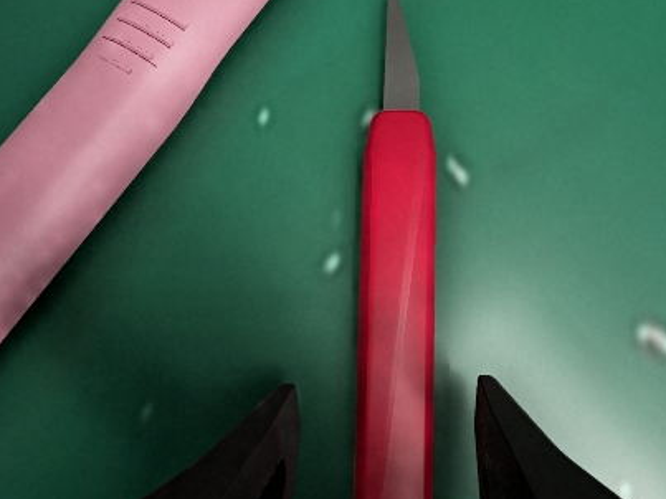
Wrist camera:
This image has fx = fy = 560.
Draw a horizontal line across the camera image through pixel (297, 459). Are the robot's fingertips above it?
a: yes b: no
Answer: a
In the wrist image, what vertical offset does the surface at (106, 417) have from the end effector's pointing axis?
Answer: down 1.0 cm
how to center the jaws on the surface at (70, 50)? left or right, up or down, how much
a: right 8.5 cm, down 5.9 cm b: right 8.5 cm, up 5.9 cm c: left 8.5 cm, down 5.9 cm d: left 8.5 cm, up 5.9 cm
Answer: d
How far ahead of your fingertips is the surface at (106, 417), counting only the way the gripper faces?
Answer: 0.7 cm
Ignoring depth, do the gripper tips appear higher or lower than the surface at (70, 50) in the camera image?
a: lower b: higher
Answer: a
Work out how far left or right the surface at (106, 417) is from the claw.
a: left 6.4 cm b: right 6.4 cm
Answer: a
